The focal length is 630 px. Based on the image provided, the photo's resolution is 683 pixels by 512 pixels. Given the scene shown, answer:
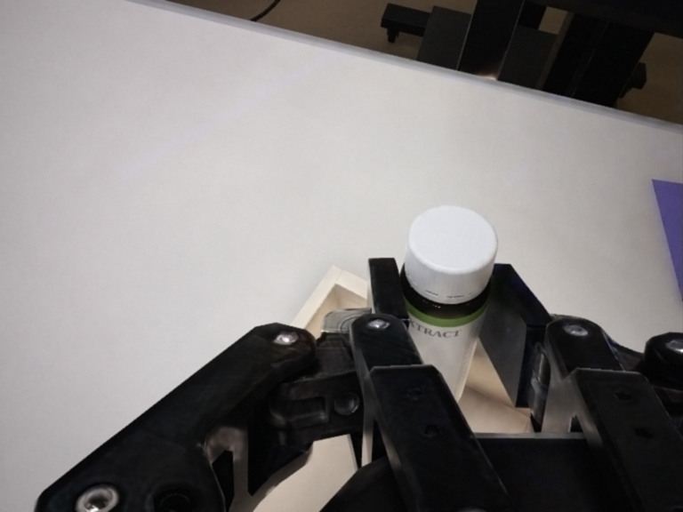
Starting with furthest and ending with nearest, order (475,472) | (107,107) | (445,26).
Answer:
(445,26)
(107,107)
(475,472)

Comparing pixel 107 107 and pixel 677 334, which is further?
pixel 107 107

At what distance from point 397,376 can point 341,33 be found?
5.304 feet

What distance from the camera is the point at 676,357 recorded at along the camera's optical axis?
0.384ft

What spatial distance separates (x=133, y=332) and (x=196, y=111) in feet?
0.424

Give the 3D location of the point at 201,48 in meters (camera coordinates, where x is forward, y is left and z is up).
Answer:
(0.351, 0.078, 0.116)

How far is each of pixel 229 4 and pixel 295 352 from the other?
1685mm

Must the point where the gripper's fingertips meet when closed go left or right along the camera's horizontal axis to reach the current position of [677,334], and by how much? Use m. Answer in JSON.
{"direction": "right", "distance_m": 0.041}

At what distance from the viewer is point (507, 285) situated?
0.501 ft

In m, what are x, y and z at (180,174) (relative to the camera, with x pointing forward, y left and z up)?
(0.292, 0.075, 0.038)

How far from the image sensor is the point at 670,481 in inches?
3.15

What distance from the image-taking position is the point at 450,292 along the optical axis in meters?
0.144

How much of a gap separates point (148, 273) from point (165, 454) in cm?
18.1

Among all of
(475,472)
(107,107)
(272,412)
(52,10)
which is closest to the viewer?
(475,472)

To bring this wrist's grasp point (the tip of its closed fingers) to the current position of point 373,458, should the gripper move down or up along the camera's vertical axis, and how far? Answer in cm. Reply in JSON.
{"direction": "down", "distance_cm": 2.3}

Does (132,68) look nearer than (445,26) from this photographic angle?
Yes

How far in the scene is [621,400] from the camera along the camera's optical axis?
0.317 ft

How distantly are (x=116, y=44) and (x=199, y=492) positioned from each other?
0.322m

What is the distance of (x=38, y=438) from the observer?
0.702 feet

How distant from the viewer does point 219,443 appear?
0.097 metres

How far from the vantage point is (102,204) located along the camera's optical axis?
27.8 centimetres

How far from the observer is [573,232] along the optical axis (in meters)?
0.294

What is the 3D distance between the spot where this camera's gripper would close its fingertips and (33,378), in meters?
0.152

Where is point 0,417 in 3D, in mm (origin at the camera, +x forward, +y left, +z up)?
(217, 118, -56)

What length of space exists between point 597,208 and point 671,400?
203 mm

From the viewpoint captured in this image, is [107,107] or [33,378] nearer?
[33,378]

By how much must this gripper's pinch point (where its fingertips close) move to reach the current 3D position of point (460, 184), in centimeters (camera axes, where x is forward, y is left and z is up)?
(13.4, -3.2, 4.5)
